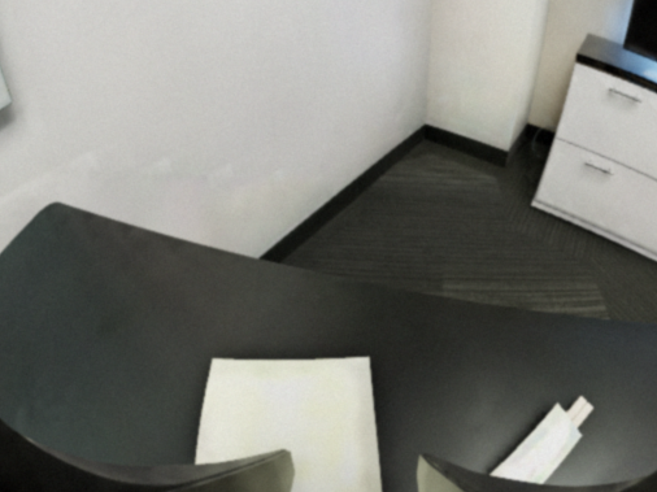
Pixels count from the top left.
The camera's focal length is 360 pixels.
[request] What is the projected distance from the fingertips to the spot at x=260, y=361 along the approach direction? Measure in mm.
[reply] 64 millimetres.
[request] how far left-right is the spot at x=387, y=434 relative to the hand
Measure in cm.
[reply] Right: 1.2 centimetres.
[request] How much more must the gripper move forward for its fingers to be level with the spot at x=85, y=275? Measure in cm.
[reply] 11.2 centimetres.
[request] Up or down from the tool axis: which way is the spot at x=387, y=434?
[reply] Down.
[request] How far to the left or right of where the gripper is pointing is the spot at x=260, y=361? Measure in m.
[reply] Left: 0.048 metres.
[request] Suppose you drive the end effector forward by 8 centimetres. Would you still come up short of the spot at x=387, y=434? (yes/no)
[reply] No.
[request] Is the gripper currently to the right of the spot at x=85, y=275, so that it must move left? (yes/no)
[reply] Yes.
